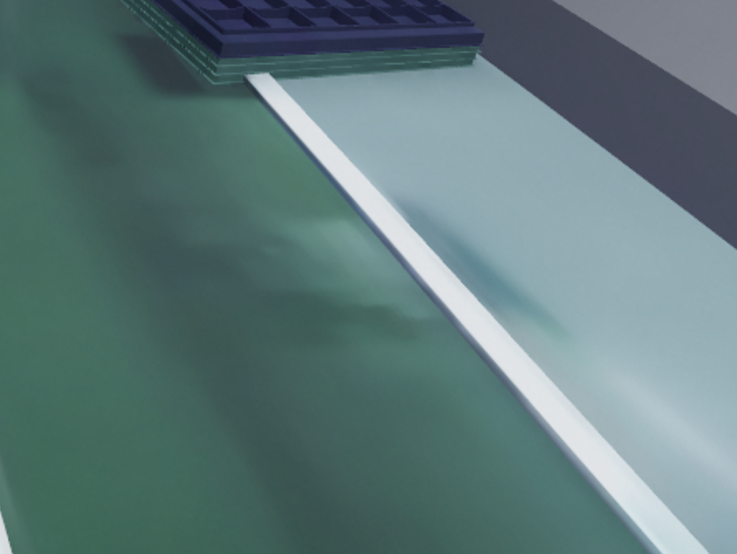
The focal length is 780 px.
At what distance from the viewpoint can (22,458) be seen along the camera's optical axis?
1.324ft

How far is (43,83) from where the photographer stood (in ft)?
2.494

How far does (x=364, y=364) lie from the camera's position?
22.80 inches

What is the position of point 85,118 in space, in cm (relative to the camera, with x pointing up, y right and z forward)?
(15.3, -27.1, 73.2)

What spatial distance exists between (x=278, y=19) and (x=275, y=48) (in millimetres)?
94

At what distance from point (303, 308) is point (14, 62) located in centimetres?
43.0

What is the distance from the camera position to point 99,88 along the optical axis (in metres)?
0.789

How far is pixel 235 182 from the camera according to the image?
0.726 m

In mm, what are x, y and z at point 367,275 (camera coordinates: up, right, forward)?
(0, -4, 675)

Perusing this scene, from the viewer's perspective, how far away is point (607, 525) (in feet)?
1.750

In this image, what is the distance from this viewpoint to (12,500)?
1.247 feet

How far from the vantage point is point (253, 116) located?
2.775ft

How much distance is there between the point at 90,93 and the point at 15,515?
51.5 cm

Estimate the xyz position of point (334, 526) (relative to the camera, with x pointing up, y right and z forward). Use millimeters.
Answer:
(-146, -20, 449)

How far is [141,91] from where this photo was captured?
811 mm
